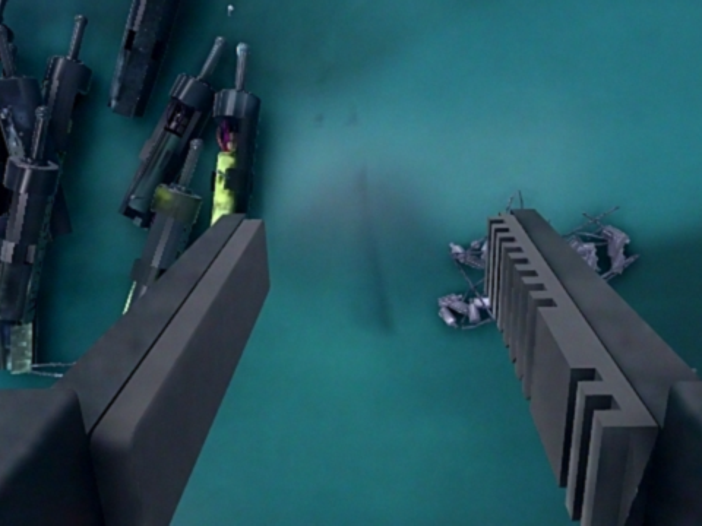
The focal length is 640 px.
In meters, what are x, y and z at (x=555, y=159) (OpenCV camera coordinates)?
(0.111, -0.056, 0.341)

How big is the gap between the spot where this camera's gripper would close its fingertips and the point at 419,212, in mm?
266

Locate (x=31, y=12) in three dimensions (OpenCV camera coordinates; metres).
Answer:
(-0.223, -0.175, 0.453)

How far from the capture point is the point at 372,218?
366 millimetres

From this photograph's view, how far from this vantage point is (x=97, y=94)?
430mm

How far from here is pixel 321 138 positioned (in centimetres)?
38.1

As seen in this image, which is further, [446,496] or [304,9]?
[304,9]

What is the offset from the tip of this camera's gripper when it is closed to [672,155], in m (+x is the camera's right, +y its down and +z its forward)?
(0.163, -0.054, 0.228)

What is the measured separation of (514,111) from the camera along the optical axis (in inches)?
13.79

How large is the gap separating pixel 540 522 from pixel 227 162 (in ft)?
0.847

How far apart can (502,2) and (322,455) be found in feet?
0.908

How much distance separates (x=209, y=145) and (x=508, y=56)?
18.8 centimetres

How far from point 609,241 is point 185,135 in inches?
9.96

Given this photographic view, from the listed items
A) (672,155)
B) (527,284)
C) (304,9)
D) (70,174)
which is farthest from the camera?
(70,174)

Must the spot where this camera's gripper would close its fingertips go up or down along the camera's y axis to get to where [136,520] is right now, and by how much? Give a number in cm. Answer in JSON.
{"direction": "down", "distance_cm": 2.1}

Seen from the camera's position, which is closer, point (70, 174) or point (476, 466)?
point (476, 466)

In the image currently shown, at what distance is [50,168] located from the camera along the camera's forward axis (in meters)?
0.364

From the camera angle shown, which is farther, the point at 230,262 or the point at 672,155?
the point at 672,155

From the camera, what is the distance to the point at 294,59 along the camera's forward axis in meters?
0.392

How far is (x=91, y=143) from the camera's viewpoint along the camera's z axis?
426 mm

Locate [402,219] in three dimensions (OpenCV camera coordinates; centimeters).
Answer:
(3.0, -2.5, 36.1)

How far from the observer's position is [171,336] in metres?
0.060

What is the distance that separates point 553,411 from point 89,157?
42.3 centimetres

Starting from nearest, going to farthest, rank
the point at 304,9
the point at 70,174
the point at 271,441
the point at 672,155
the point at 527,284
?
1. the point at 527,284
2. the point at 672,155
3. the point at 271,441
4. the point at 304,9
5. the point at 70,174

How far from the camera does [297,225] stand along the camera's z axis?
37.9 cm

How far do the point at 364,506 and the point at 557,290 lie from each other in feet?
1.022

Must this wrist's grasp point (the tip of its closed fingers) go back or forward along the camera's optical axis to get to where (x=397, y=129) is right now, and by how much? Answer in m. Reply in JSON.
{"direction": "forward", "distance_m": 0.271}
